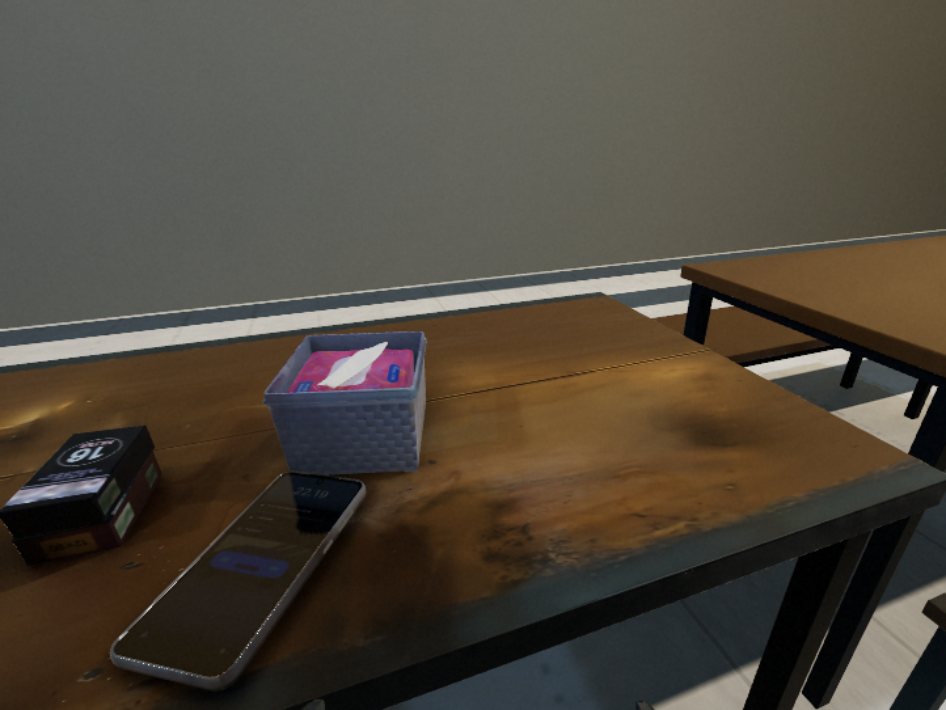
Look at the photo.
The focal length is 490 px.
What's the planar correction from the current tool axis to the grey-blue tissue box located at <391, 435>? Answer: 9.0 centimetres left, 4.2 centimetres up
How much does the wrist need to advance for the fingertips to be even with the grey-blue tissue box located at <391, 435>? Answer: 27.6 centimetres
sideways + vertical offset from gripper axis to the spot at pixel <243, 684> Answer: 13.9 centimetres left, 7.9 centimetres down
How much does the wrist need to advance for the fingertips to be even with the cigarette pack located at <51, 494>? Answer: 19.7 centimetres
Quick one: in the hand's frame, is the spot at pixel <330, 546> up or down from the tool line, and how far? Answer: 3.4 centimetres down
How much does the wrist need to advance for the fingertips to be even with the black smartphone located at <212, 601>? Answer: 16.2 centimetres
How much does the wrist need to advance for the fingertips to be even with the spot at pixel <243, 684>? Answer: 12.7 centimetres
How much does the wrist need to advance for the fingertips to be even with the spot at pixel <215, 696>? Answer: 12.1 centimetres
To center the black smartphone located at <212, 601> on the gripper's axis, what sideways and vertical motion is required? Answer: 17.7 centimetres left, 4.9 centimetres down
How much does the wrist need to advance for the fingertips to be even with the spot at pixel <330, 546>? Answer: 21.7 centimetres
